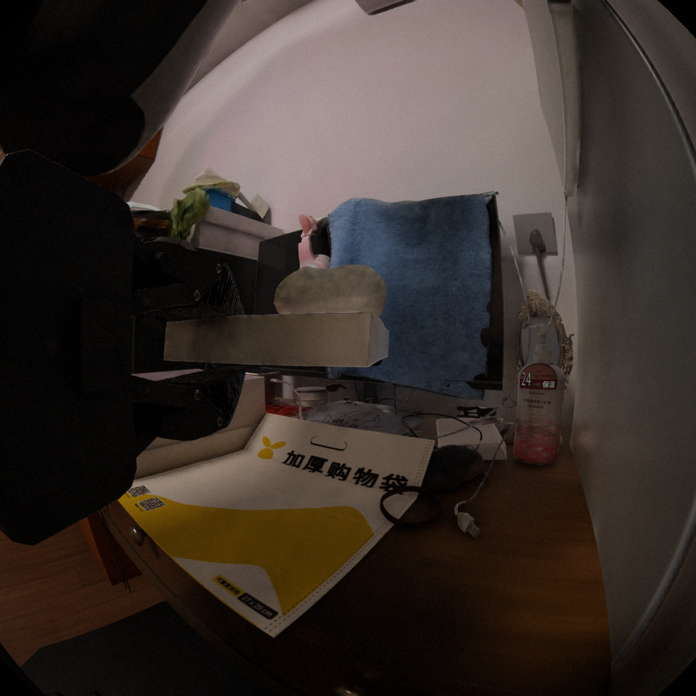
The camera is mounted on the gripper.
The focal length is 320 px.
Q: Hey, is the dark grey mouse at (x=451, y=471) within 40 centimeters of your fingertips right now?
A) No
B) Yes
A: B
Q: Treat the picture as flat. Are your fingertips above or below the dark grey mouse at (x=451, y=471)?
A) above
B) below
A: A
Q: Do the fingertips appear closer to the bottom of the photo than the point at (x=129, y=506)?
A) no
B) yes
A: A
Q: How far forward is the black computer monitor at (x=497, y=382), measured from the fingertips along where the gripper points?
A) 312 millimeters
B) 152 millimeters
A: A
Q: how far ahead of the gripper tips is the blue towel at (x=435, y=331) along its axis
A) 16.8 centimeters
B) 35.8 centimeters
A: B
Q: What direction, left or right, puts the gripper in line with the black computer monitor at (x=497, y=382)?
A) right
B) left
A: A
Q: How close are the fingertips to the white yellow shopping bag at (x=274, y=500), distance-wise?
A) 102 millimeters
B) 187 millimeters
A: B
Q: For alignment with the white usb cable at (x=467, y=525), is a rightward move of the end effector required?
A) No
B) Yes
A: B
